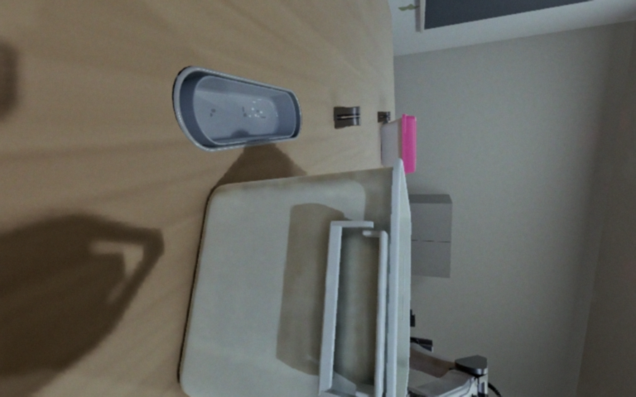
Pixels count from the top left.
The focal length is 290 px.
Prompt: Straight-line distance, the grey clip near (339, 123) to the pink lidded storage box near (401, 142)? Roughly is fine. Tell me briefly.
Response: Close to 0.69 m.

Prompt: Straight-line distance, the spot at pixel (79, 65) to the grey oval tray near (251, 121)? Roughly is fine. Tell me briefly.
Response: Close to 0.20 m.

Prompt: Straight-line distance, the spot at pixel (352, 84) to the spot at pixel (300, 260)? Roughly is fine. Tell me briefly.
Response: Close to 0.63 m.

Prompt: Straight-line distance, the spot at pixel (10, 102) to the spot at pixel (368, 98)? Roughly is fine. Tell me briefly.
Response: Close to 0.92 m.

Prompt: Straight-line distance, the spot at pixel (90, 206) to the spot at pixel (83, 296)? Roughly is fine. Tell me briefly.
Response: Close to 0.04 m.

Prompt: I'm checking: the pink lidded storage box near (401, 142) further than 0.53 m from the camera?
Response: Yes.

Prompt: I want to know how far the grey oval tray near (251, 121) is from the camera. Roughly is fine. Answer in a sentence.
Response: Its depth is about 0.33 m.

